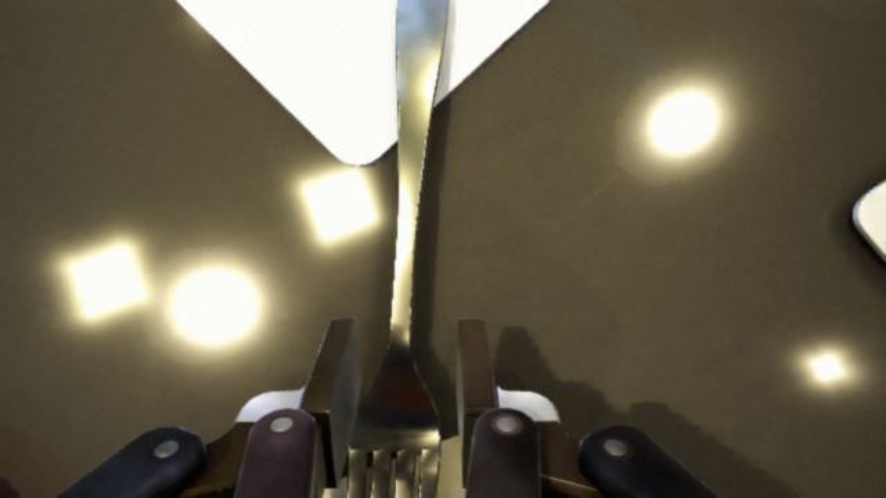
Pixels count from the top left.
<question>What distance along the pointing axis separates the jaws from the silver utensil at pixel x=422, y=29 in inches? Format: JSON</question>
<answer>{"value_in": 2.9}</answer>
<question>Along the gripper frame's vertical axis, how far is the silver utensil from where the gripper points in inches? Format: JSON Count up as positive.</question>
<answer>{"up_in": 3.0}</answer>
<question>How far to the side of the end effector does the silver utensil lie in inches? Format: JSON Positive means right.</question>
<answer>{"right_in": 0.1}</answer>
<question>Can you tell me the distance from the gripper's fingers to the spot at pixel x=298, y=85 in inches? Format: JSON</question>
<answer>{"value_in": 3.9}</answer>
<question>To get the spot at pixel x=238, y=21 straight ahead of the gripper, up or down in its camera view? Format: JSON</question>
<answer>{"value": "up"}</answer>
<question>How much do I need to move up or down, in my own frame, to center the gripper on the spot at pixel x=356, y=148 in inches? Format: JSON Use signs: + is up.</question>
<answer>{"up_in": 1.6}</answer>
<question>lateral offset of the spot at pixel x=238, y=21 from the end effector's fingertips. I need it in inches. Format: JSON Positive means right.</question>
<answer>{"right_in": -2.4}</answer>
